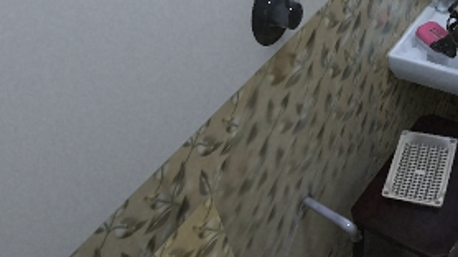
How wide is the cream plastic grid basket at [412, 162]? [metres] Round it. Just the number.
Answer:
0.2
